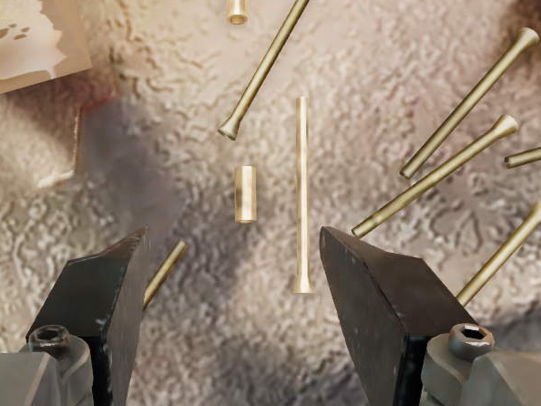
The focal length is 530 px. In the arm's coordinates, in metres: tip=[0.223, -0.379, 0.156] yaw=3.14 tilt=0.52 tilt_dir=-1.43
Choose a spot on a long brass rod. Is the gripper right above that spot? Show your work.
Long brass rod: pixel (412, 192)
Where the gripper would land: (241, 257)
Offset right in the image ≈ 0.064 m
Offset up in the image ≈ 0.023 m
Image right, in the arm's axes = (cos(yaw), sin(yaw)) = (cos(3.14), sin(3.14)) = (-1.000, 0.002)
Image up, in the arm's axes = (-sin(yaw), cos(yaw)) = (-0.002, -1.000)
Move = offset right * image right + offset up * image up = 0.064 * (-1.000, 0.002) + 0.023 * (-0.002, -1.000) = (-0.064, -0.023) m
Target = tip + move = (0.223, -0.379) + (-0.064, -0.023) = (0.159, -0.402) m
Length of the move = sqrt((-0.064)^2 + (-0.023)^2) = 0.068 m
Lined up (within 0.02 m)? 0.068 >= 0.02, so no
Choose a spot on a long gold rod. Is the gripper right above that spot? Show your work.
Long gold rod: pixel (301, 161)
Where the gripper would land: (241, 257)
Offset right in the image ≈ 0.024 m
Offset up in the image ≈ 0.036 m
Image right, in the arm's axes = (cos(yaw), sin(yaw)) = (cos(3.14), sin(3.14)) = (-1.000, 0.002)
Image up, in the arm's axes = (-sin(yaw), cos(yaw)) = (-0.002, -1.000)
Move = offset right * image right + offset up * image up = 0.024 * (-1.000, 0.002) + 0.036 * (-0.002, -1.000) = (-0.024, -0.036) m
Target = tip + move = (0.223, -0.379) + (-0.024, -0.036) = (0.199, -0.415) m
Length of the move = sqrt((-0.024)^2 + (-0.036)^2) = 0.043 m
Lined up (within 0.02 m)? 0.043 >= 0.02, so no
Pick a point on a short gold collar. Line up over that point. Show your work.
Short gold collar: pixel (243, 181)
Where the gripper would land: (241, 257)
Offset right in the image ≈ 0.002 m
Offset up in the image ≈ 0.029 m
Image right, in the arm's axes = (cos(yaw), sin(yaw)) = (cos(3.14), sin(3.14)) = (-1.000, 0.002)
Image up, in the arm's axes = (-sin(yaw), cos(yaw)) = (-0.002, -1.000)
Move = offset right * image right + offset up * image up = 0.002 * (-1.000, 0.002) + 0.029 * (-0.002, -1.000) = (-0.002, -0.029) m
Target = tip + move = (0.223, -0.379) + (-0.002, -0.029) = (0.221, -0.408) m
Length of the move = sqrt((-0.002)^2 + (-0.029)^2) = 0.029 m
Lined up before moving (within 0.02 m)? 0.029 >= 0.02, so no
